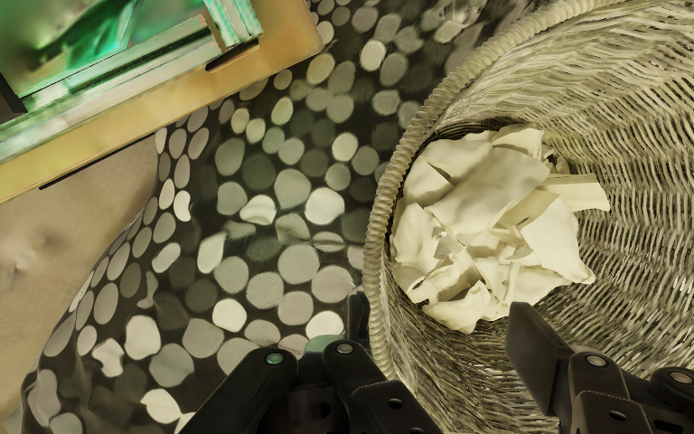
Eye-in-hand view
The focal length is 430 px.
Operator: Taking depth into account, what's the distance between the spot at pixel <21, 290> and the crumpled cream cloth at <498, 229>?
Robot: 130.6 centimeters
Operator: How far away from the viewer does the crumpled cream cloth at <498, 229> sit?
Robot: 36.6 centimeters
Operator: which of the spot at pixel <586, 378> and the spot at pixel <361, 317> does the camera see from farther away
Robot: the spot at pixel <361, 317>
